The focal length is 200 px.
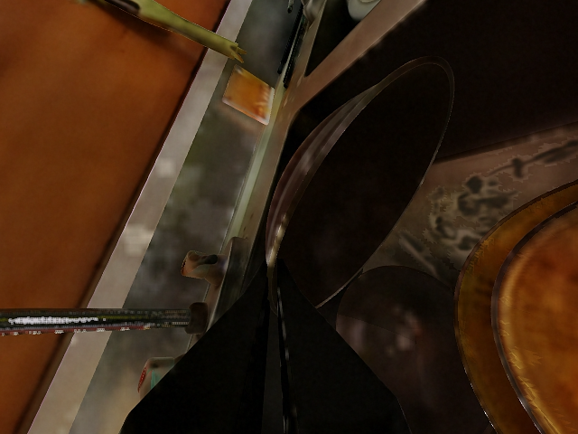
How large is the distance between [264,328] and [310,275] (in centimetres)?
9.2

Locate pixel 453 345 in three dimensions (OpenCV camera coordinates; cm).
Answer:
(15.5, 12.1, 18.8)

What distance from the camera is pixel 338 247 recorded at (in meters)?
0.200

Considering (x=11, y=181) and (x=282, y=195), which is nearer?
(x=282, y=195)

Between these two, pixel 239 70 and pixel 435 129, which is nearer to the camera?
pixel 435 129

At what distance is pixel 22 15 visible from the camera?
0.711 ft

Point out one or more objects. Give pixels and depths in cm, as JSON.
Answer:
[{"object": "yellow-green vegetable peeler", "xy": [145, 7], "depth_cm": 25.1}, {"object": "curved tap spout", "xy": [21, 320], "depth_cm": 13.3}]

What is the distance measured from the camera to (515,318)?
12.3cm

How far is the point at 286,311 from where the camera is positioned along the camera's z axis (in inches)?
2.42

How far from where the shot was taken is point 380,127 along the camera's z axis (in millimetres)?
147

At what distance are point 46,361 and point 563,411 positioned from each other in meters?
0.411

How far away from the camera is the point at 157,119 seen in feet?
0.916

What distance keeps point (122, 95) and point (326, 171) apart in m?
0.290

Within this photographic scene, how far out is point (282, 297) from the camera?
0.069 meters

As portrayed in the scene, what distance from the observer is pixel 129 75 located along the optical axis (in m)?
0.265

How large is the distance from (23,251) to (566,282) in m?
0.451

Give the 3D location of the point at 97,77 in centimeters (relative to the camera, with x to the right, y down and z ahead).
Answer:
(-23.7, -17.3, 24.8)

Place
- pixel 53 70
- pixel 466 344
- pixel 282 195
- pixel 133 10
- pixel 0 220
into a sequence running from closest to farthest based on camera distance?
pixel 282 195 → pixel 466 344 → pixel 0 220 → pixel 53 70 → pixel 133 10
